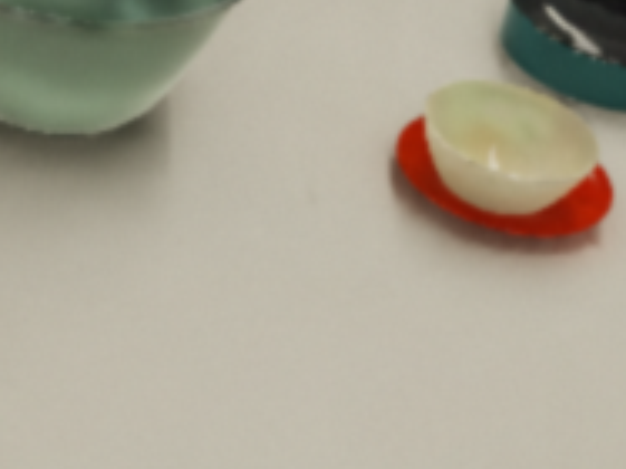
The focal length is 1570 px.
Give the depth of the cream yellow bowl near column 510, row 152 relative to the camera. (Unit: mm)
The cream yellow bowl near column 510, row 152 sits 753 millimetres from the camera.
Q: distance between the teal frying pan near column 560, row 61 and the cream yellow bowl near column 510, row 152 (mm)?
The cream yellow bowl near column 510, row 152 lies at a distance from the teal frying pan near column 560, row 61 of about 92 millimetres.
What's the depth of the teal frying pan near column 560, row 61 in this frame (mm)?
In camera coordinates, the teal frying pan near column 560, row 61 has a depth of 822 millimetres.
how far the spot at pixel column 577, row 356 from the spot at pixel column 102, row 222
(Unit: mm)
The spot at pixel column 102, row 222 lies at a distance from the spot at pixel column 577, row 356 of about 206 millimetres.
